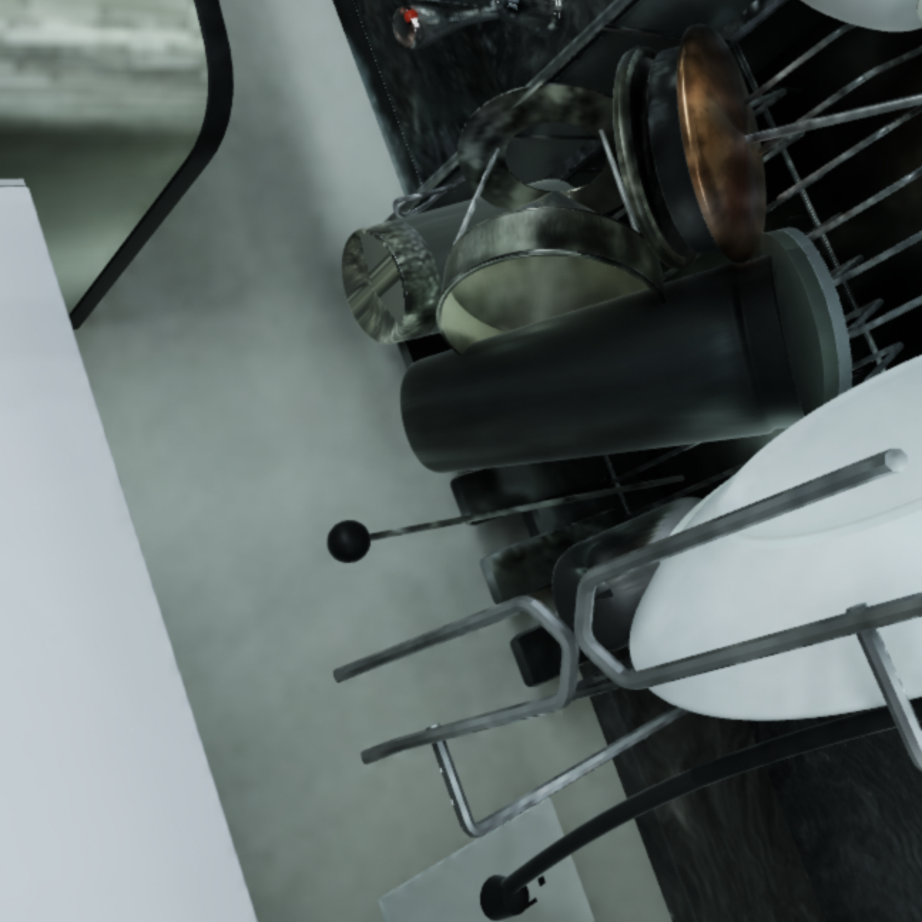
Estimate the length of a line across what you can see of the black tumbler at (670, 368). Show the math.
Real span ≈ 20.9 cm
Edges: (419, 461), (840, 306)
Apparent span = √((840 - 419)² + (461 - 306)²) = 449 px
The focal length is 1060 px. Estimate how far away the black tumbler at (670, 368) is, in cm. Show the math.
Depth = focal length · real span / apparent span = 1060 · 20.9 / 449 = 49.3 cm
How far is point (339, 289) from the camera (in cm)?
61.9
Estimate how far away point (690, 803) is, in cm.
62.4
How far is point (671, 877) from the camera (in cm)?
60.3
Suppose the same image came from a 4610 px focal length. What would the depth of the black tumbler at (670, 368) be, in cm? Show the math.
Depth = focal length · real span / apparent span = 4610 · 20.9 / 449 = 214.6 cm
